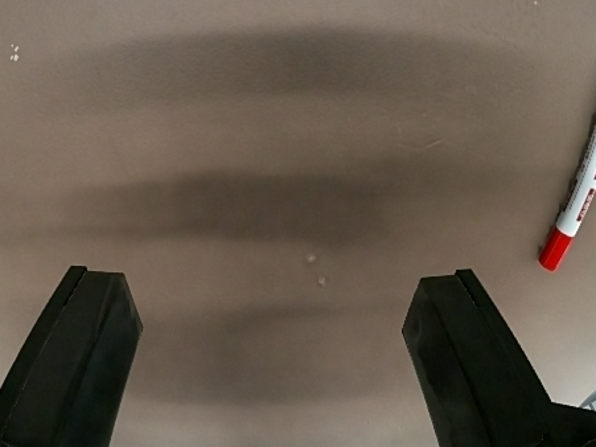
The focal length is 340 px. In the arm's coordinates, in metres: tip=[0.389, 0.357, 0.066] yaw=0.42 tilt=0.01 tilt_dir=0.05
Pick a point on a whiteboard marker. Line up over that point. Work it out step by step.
Whiteboard marker: pixel (582, 187)
Where the gripper would land: (269, 160)
Error right in the image ≈ 0.198 m
Error up in the image ≈ -0.006 m
Image right, in the arm's axes = (cos(yaw), sin(yaw)) = (cos(0.42), sin(0.42)) = (0.913, 0.408)
Image up, in the arm's axes = (-sin(yaw), cos(yaw)) = (-0.408, 0.913)
Move = error right * image right + error up * image up = 0.198 * (0.913, 0.408) + (-0.006) * (-0.408, 0.913) = (0.183, 0.075) m
New position = tip + move = (0.389, 0.357) + (0.183, 0.075) = (0.572, 0.432) m
Length of the move = sqrt(0.183^2 + 0.075^2) = 0.198 m
Lined up before the move (within 0.02 m)? 0.198 >= 0.02, so no
